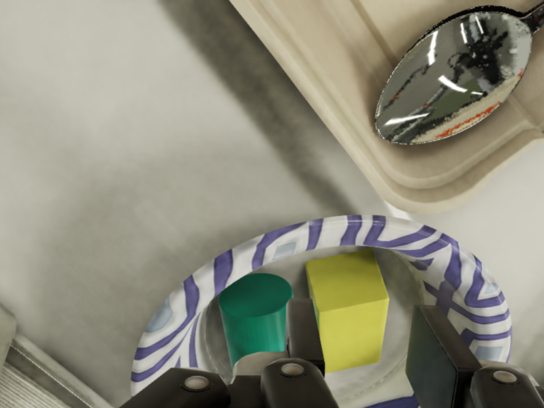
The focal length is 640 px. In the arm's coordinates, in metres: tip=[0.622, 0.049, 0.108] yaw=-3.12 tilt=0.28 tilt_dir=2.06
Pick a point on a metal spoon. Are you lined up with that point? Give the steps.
Metal spoon: at (408, 107)
Going straight down, the gripper lands at: (321, 237)
Offset right in the picture: about 0.034 m
Offset up in the picture: about 0.036 m
Picture right, in the arm's axes = (cos(yaw), sin(yaw)) = (cos(-3.12), sin(-3.12)) = (-1.000, -0.022)
Picture up, in the arm's axes = (-sin(yaw), cos(yaw)) = (0.022, -1.000)
Move = offset right * picture right + offset up * picture up = 0.034 * (-1.000, -0.022) + 0.036 * (0.022, -1.000) = (-0.033, -0.037) m
Target = tip + move = (0.622, 0.049) + (-0.033, -0.037) = (0.589, 0.012) m
Length of the move = sqrt((-0.033)^2 + (-0.037)^2) = 0.050 m
Lined up (within 0.02 m)? 0.050 >= 0.02, so no
